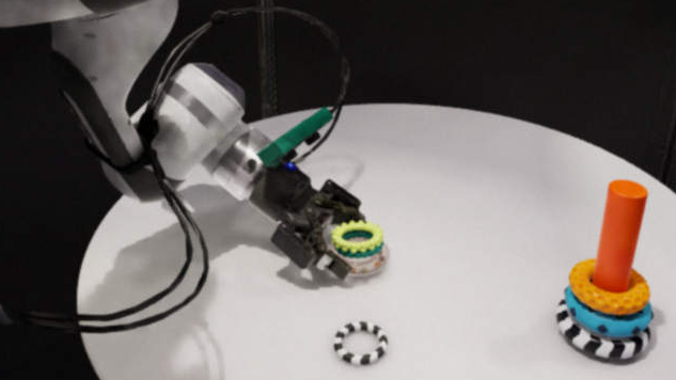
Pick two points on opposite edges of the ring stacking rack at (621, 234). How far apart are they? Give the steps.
Actual span ≈ 3.9 cm
Edges: (600, 232), (637, 240)
Span in the image = sqrt((637 - 600)^2 + (240 - 232)^2) = 38 px
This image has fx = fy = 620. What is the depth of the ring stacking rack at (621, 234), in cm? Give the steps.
Depth = focal length * actual span / span in the image = 620 * 3.9 / 38 = 63.6 cm
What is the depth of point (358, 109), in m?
1.321
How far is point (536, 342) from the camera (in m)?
0.720
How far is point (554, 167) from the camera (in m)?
1.117
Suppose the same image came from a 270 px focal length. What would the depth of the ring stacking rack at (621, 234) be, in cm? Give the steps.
Depth = focal length * actual span / span in the image = 270 * 3.9 / 38 = 27.7 cm
